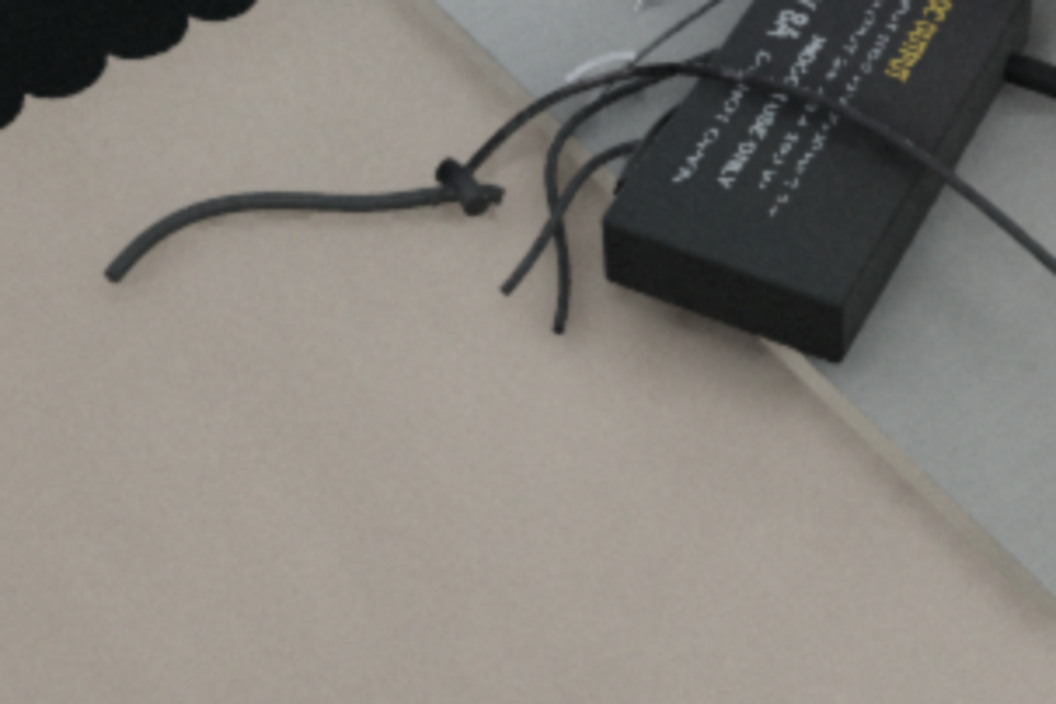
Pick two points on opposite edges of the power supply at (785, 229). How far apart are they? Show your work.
True span ≈ 9.5 cm
Edge pixels: (641, 157), (888, 281)
Span in the image = √((888 - 641)² + (281 - 157)²) = 276 px
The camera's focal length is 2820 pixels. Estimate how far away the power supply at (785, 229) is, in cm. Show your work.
Distance = focal length × true span / span in the image = 2820 × 9.5 / 276 = 97.1 cm
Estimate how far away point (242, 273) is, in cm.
98.5
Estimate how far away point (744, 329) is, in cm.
95.3
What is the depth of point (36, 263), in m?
0.984
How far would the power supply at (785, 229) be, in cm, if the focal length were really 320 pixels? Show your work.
Distance = focal length × true span / span in the image = 320 × 9.5 / 276 = 11.0 cm
